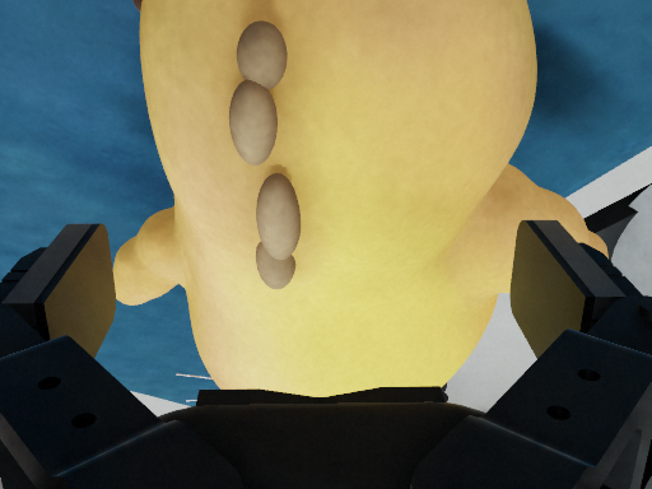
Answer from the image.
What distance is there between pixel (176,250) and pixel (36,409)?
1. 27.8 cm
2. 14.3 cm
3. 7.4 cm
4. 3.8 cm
2. 14.3 cm
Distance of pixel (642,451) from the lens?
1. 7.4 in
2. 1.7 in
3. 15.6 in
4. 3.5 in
4. 3.5 in
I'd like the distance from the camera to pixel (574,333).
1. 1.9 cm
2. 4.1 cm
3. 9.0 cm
3. 9.0 cm
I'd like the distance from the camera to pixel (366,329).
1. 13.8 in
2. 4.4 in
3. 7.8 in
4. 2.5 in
3. 7.8 in
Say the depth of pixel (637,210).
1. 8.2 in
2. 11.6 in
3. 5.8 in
2. 11.6 in
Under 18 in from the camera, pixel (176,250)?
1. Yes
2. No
1. Yes
